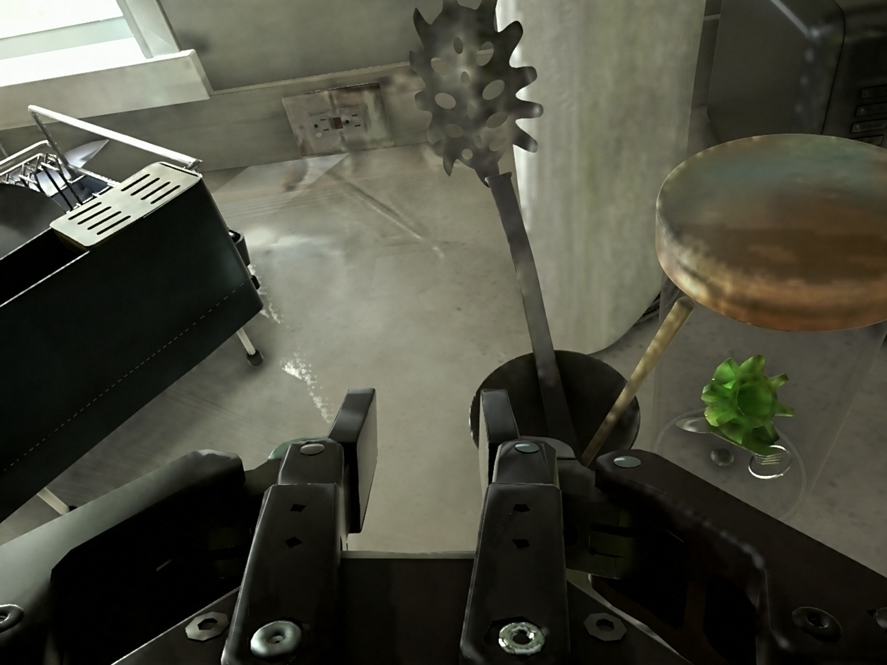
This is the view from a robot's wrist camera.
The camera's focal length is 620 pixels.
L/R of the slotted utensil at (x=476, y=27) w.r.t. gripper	right
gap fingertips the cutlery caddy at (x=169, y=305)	377 millimeters
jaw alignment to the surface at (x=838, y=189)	right 182 millimeters, then up 59 millimeters
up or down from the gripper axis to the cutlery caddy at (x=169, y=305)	down
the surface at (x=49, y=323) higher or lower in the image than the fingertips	higher
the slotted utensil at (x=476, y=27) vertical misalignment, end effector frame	up 131 millimeters
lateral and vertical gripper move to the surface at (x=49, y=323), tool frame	left 258 millimeters, then down 31 millimeters
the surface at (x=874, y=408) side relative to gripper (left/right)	right
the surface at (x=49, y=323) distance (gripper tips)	358 millimeters
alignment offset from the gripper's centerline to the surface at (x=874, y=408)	right 313 millimeters, then down 97 millimeters
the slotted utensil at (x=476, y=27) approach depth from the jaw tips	152 millimeters
